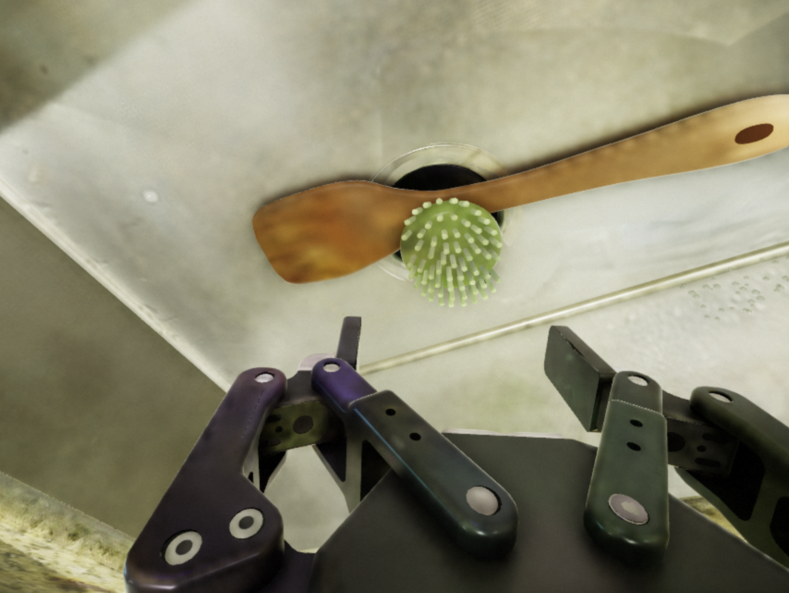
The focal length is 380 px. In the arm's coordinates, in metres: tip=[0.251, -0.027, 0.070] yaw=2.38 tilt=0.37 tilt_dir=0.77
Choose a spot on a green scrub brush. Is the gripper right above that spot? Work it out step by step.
Green scrub brush: at (453, 252)
Going straight down, the gripper lands at: (432, 220)
Offset right in the image: about 0.016 m
Offset up in the image: about -0.022 m
Image right, in the arm's axes = (cos(yaw), sin(yaw)) = (cos(2.38), sin(2.38)) = (-0.724, 0.690)
Image up, in the arm's axes = (-sin(yaw), cos(yaw)) = (-0.690, -0.724)
Move = offset right * image right + offset up * image up = 0.016 * (-0.724, 0.690) + (-0.022) * (-0.690, -0.724) = (0.004, 0.027) m
Goal = tip + move = (0.251, -0.027) + (0.004, 0.027) = (0.255, 0.000) m
Length of the move = sqrt(0.004^2 + 0.027^2) = 0.027 m
Lined up (within 0.02 m)? 0.027 >= 0.02, so no
